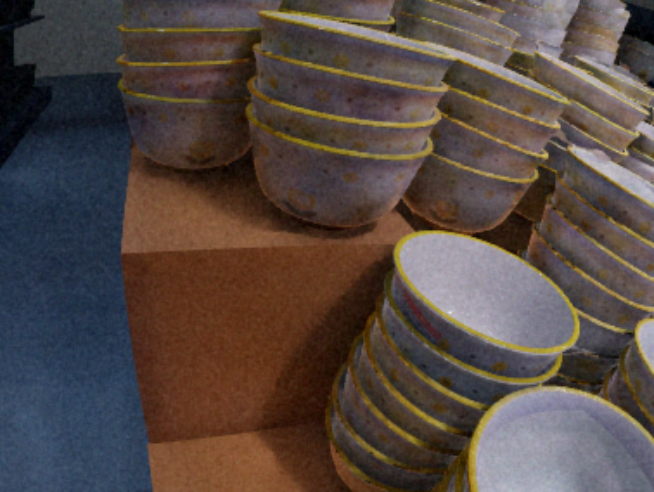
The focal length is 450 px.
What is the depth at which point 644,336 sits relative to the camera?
0.246 m

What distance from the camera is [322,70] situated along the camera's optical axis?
0.207 meters

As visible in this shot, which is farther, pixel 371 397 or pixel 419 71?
pixel 371 397

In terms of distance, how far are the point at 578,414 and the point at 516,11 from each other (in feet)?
1.645

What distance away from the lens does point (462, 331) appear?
19.9cm

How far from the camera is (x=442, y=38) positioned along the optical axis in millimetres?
353

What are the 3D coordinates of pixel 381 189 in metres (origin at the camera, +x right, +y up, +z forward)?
(0.031, 0.032, 0.252)

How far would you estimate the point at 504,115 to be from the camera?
10.39 inches

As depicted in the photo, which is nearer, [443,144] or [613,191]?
[613,191]

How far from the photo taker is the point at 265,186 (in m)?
0.270

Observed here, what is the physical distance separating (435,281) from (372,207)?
0.254 feet

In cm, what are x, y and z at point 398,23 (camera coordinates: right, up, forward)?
(6.8, 21.2, 38.6)

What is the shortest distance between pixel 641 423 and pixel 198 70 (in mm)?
335

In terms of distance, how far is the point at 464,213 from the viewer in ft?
1.017

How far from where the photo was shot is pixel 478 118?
272 mm

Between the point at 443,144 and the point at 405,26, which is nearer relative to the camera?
the point at 443,144

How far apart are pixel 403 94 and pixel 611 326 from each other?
199 mm

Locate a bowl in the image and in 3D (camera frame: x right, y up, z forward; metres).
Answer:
(608, 271), at (0.179, -0.012, 0.245)
